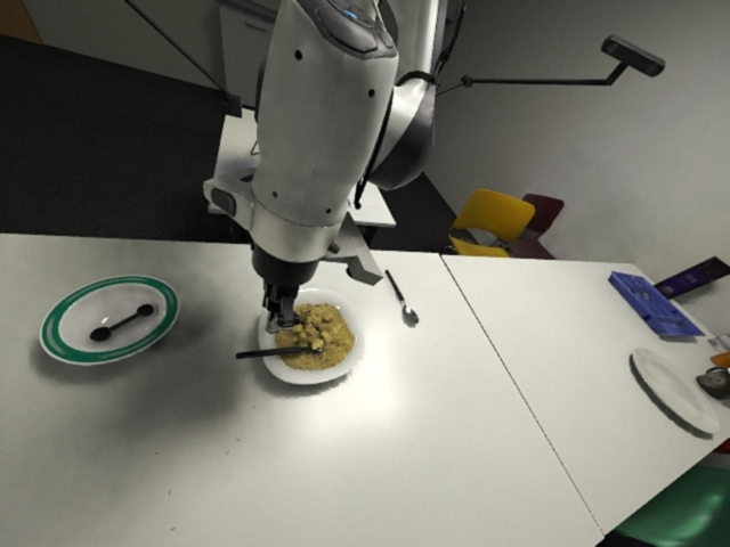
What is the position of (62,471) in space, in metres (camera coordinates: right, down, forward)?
(-0.390, 0.255, 0.307)

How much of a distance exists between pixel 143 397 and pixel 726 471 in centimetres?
153.6

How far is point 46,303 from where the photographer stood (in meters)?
0.415

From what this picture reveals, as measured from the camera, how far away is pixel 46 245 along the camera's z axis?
1.561ft

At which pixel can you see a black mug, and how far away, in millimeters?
(721,392), 817 millimeters

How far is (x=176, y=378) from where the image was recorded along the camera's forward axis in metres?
0.404

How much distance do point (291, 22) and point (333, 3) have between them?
29mm

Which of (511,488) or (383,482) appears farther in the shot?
(511,488)

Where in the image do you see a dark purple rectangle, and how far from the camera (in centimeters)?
(672, 284), 124.8 centimeters

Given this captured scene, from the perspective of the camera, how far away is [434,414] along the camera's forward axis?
501mm

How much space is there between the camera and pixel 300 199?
0.613ft

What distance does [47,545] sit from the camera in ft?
0.889

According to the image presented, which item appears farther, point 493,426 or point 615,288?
point 615,288

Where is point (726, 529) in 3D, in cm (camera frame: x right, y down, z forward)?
(90.0, 63.9, 59.5)

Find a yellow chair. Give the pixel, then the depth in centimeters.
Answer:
(492,207), 147.8 centimeters

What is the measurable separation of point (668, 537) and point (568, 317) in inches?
22.46

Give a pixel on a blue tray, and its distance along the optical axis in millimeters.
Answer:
[656,311], 1052 millimeters

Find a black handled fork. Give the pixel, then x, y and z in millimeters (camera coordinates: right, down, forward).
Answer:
[240,354], at (-212, 139, 405)

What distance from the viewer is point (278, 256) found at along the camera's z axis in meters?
0.225

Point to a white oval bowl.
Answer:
(314,298)

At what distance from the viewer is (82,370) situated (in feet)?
1.227

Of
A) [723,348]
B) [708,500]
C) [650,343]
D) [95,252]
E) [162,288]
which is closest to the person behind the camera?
[162,288]

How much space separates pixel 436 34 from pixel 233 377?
0.565 m
